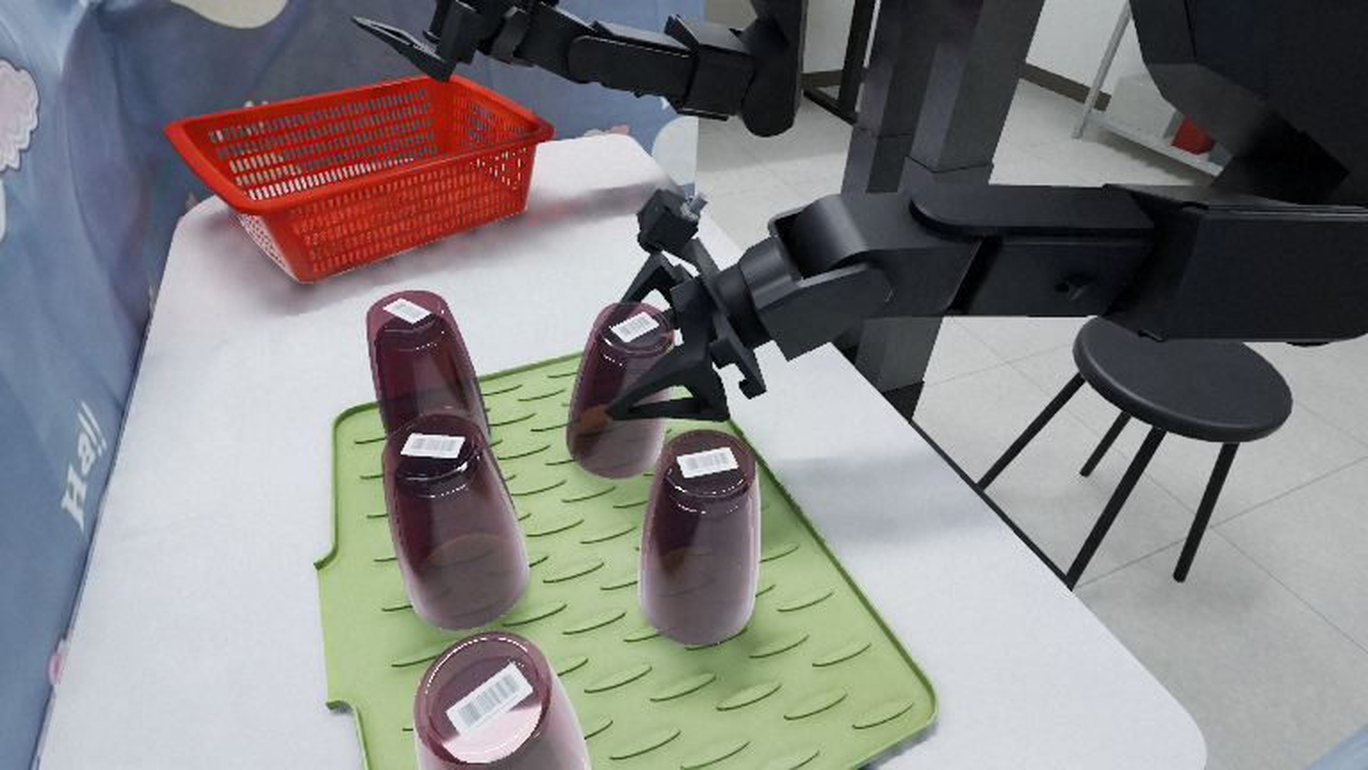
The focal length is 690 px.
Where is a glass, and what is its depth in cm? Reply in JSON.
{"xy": [606, 373], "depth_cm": 45.1}
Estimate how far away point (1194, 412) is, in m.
1.045
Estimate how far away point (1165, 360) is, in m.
1.142
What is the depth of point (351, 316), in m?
0.679
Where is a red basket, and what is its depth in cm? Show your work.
Location: (285, 230)
Endpoints: (226, 204), (536, 148)
Span in the image = √((536 − 226)² + (204 − 148)²) = 315 px
Real span ≈ 31.8 cm
Distance from the camera = focal length × real span / span in the image = 690 × 31.8 / 315 = 69.7 cm
